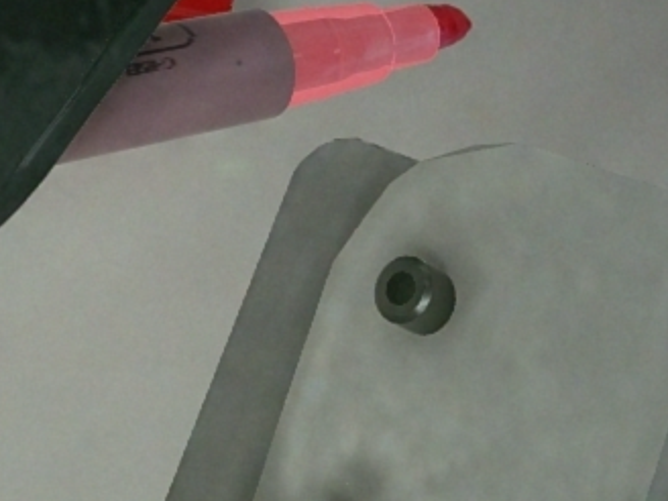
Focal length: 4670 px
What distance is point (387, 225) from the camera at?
Depth: 37.3 centimetres.
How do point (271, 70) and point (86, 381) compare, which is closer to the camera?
Looks like point (271, 70).
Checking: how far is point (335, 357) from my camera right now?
About 37.3 centimetres from the camera.
